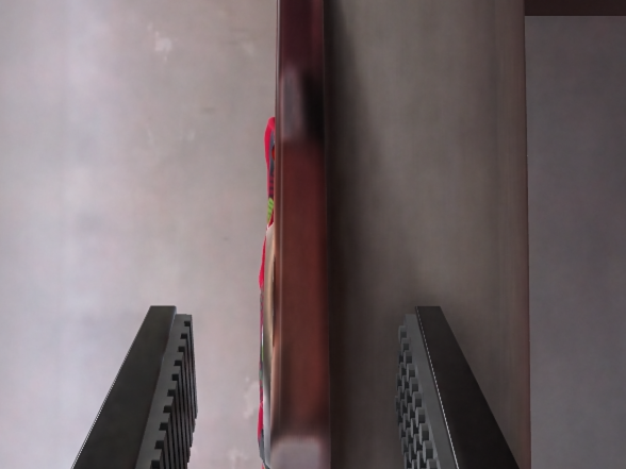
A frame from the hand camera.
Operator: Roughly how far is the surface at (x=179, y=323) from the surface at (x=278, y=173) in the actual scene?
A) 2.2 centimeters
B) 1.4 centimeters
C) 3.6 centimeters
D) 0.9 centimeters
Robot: C
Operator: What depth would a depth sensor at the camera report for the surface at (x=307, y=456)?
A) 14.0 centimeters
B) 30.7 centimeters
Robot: A
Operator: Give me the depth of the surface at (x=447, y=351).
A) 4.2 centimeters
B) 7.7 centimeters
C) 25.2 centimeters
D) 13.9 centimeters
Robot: D
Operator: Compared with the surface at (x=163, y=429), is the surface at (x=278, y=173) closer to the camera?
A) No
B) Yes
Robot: A
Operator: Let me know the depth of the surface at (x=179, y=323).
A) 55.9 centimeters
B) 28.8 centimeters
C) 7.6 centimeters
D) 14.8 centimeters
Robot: D
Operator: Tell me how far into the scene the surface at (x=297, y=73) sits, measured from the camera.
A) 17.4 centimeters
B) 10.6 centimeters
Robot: A
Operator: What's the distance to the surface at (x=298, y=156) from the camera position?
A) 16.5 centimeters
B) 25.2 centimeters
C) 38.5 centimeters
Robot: A
